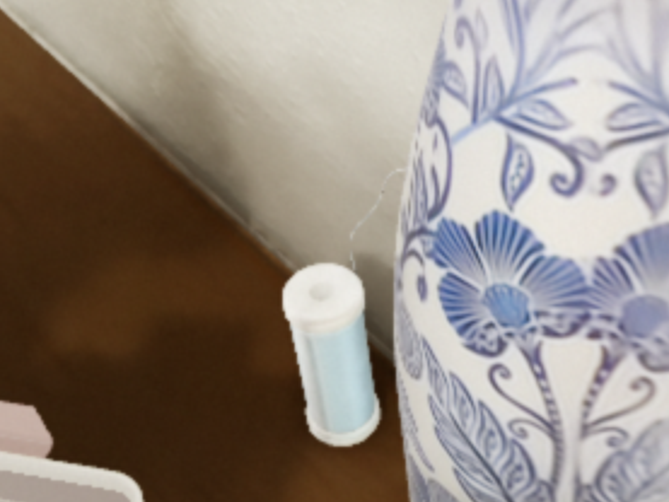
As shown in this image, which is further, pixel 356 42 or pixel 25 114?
pixel 25 114

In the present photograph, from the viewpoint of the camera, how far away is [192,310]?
0.453 metres

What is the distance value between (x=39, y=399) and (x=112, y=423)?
28 millimetres

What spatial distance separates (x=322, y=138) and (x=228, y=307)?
0.270ft

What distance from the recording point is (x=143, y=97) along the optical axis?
0.512m

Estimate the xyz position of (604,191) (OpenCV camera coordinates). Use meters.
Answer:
(0.039, -0.009, 0.183)

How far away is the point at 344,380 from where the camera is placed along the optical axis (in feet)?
1.252

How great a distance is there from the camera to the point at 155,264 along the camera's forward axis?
0.470 metres

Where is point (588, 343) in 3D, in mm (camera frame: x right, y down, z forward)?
(39, 15, 198)

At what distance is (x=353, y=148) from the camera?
0.385 m

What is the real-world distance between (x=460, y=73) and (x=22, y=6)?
42.5 cm

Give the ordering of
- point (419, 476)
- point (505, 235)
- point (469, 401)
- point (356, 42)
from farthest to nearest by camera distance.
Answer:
1. point (356, 42)
2. point (419, 476)
3. point (469, 401)
4. point (505, 235)

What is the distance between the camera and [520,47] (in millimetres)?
178

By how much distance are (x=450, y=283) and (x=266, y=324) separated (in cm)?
24.2

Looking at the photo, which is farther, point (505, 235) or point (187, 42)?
point (187, 42)

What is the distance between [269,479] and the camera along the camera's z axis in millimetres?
400

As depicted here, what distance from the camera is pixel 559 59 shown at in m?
0.175
